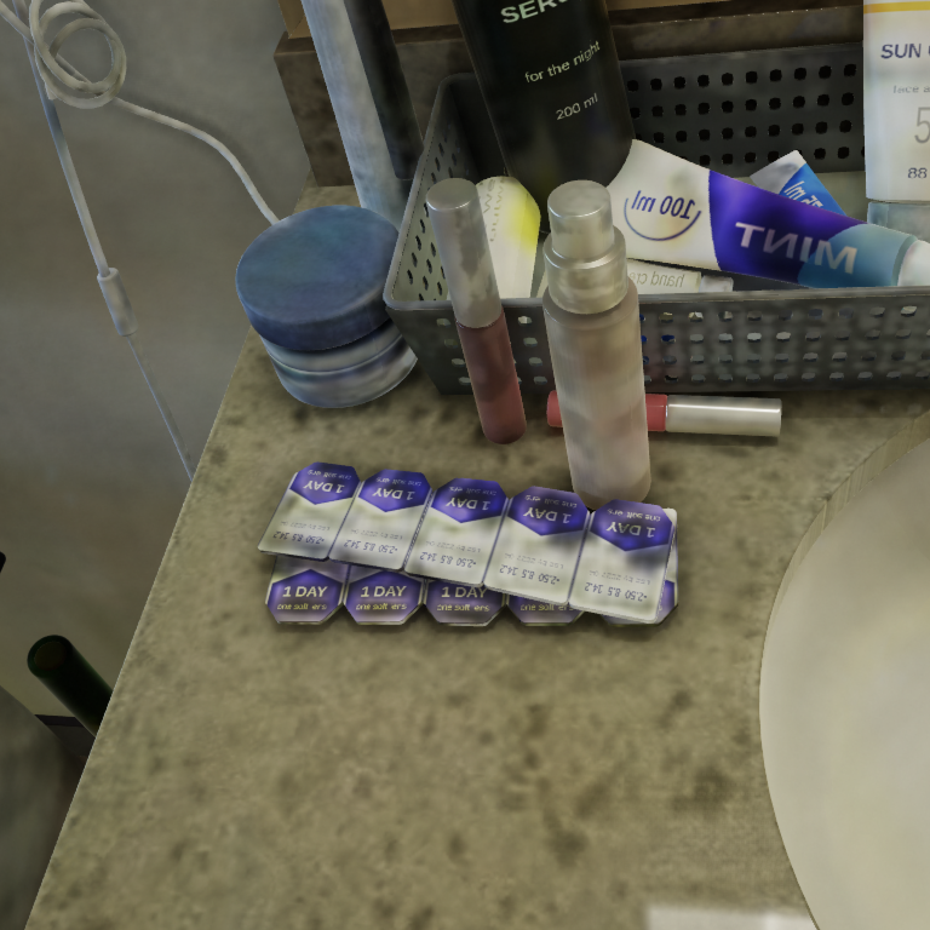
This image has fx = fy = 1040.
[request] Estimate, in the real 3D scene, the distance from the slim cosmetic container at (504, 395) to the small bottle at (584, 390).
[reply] 63 mm.
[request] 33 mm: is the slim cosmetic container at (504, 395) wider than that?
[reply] No.
